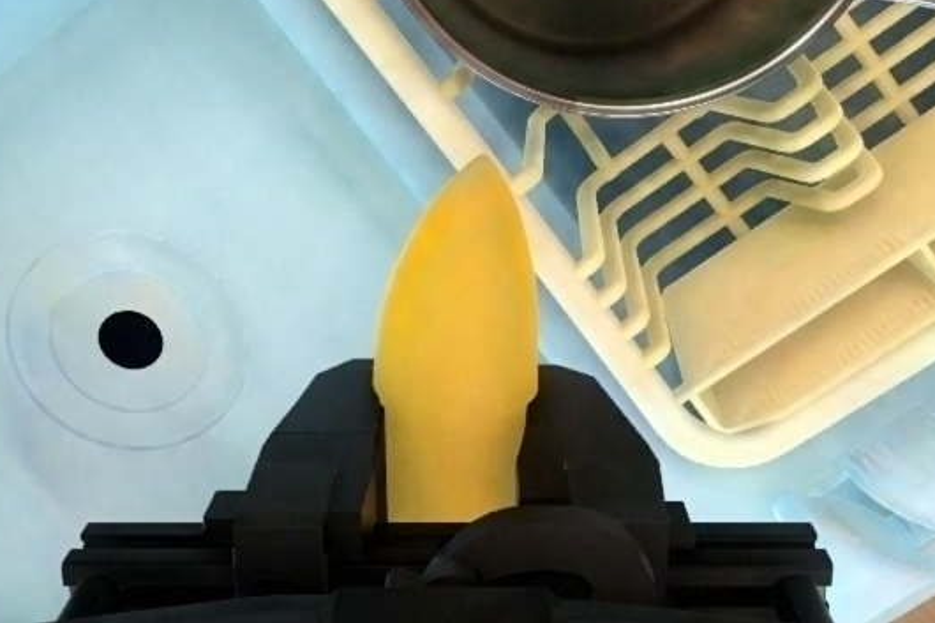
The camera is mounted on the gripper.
Prompt: L/R offset to the yellow dish rack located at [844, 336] from the tips? Use a full sentence.
Response: The lateral move that lines the hand up with the yellow dish rack is 0.084 m to the right.

Prompt: Determine the axial distance between the fingertips and the yellow dish rack. Use a full sentence.
Response: The axial distance from the jaws to the yellow dish rack is 0.047 m.

